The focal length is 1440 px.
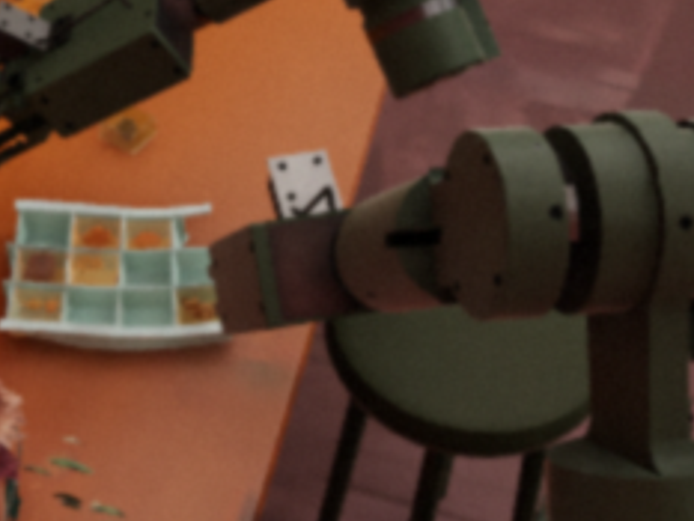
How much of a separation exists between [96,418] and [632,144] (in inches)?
20.29

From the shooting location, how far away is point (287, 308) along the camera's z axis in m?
0.532

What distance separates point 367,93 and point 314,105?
4.4 centimetres

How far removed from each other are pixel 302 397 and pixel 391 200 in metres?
1.366

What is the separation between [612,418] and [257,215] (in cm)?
56.9

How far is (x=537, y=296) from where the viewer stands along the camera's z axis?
1.322 ft

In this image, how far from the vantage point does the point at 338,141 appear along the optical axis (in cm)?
104.5

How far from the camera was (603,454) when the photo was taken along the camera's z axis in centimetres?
44.0

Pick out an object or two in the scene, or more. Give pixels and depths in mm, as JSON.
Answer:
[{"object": "light blue tray", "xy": [105, 314], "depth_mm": 907}]

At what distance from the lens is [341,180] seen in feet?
3.335

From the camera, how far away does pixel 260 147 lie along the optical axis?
1.033 meters

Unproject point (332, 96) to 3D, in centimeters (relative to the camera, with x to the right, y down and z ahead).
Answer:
(-1.1, -12.4, 107.9)

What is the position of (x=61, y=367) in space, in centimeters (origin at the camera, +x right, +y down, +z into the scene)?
(-17.5, 6.6, 87.7)

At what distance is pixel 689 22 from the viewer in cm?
244.5

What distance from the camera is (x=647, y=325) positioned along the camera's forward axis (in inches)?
16.25
